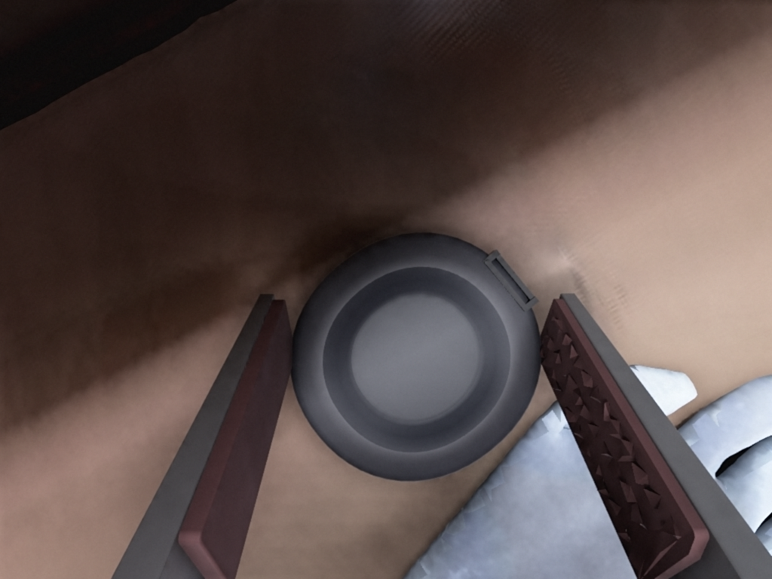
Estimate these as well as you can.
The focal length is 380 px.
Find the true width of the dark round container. 6.8 cm
